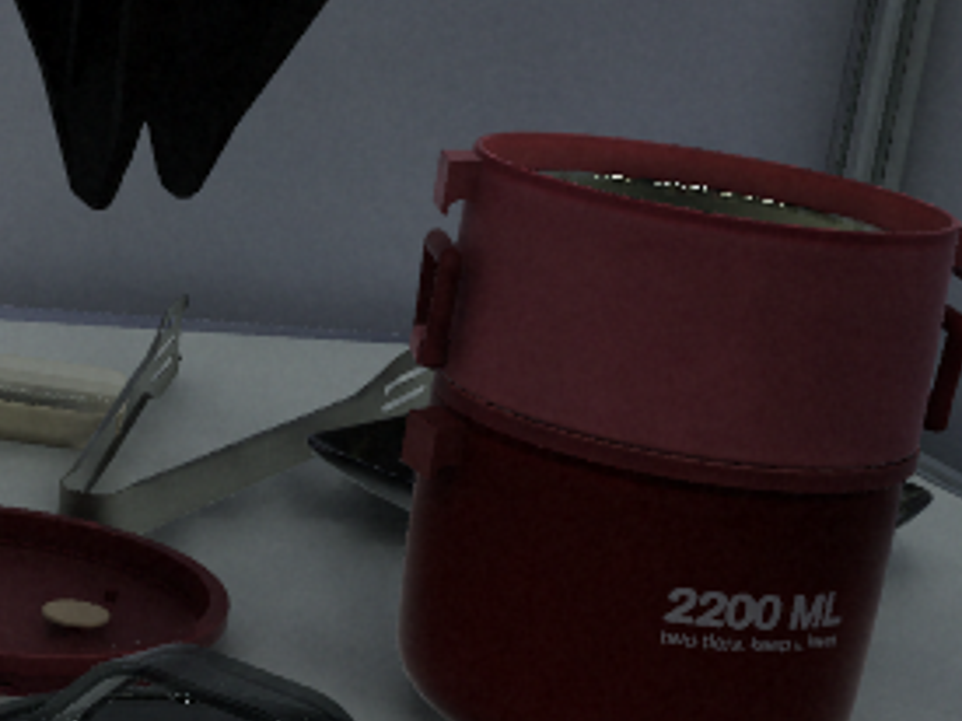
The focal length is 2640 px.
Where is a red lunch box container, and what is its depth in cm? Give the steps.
Position in the image: (599, 617)
Edges: (402, 557), (867, 657)
Apparent size = √((867 − 402)² + (657 − 557)²) = 476 px
Physical size ≈ 14.0 cm
Depth = focal length × physical size ÷ apparent size = 2640 × 14.0 ÷ 476 = 77.6 cm
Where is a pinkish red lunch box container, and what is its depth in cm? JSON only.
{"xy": [736, 330], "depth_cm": 71.5}
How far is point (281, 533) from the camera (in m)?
0.96
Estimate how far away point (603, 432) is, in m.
0.73
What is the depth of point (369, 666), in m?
0.83
